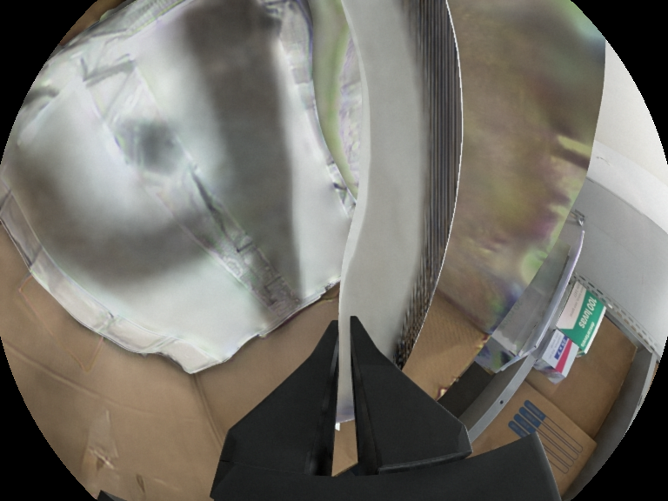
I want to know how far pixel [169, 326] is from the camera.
243 mm
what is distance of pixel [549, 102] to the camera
76 mm
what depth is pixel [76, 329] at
151 mm
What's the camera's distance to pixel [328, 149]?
261 mm
